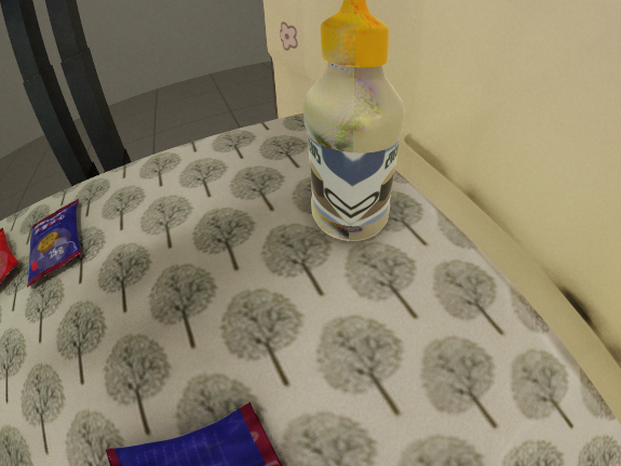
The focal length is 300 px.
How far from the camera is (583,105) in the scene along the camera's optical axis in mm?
120

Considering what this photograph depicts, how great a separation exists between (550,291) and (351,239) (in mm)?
191

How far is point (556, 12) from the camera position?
103mm

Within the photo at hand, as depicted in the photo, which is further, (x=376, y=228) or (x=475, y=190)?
(x=475, y=190)

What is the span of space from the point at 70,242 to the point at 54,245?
19mm

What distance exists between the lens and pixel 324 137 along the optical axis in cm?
15.7

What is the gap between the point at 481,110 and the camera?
0.674 feet

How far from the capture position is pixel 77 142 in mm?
503

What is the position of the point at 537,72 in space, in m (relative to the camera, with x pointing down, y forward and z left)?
(-0.108, 0.142, -0.156)

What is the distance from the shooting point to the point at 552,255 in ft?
0.608

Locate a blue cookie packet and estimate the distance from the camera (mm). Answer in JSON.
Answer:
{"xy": [44, 247], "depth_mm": 202}

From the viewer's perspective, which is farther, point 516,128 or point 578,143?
point 516,128

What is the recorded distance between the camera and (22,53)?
28.9 cm

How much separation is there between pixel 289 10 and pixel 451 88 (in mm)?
373

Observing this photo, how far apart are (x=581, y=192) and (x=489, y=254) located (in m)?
0.136

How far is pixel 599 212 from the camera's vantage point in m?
0.135

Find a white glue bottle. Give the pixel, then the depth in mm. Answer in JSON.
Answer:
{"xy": [342, 163], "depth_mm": 166}

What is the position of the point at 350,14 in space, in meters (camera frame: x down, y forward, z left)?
(-0.106, 0.117, -0.019)

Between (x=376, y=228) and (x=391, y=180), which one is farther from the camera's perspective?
(x=376, y=228)
